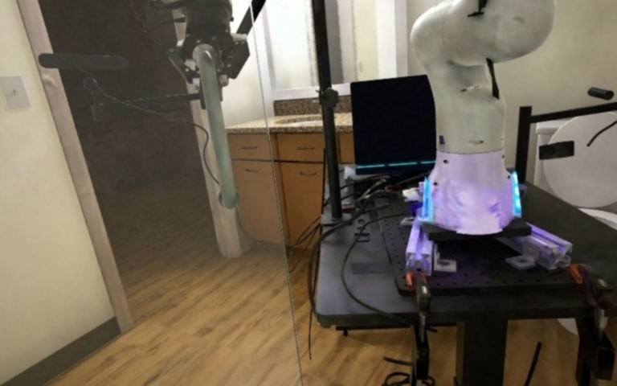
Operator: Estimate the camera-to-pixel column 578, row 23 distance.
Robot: I'd estimate 163 cm.
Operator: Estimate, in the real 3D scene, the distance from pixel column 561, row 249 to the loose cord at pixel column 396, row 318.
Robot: About 30 cm, straight-line.
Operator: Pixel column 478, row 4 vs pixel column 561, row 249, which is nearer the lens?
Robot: I'd say pixel column 478, row 4.
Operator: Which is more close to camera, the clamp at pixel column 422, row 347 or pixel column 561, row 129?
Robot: The clamp at pixel column 422, row 347 is closer to the camera.
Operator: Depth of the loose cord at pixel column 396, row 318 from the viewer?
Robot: 54 cm or so.
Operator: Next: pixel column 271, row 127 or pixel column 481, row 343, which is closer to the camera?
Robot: That's pixel column 481, row 343.
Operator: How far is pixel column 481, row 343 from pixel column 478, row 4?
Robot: The distance is about 56 cm.
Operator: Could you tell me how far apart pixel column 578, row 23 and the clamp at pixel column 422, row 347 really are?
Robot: 182 cm or so.
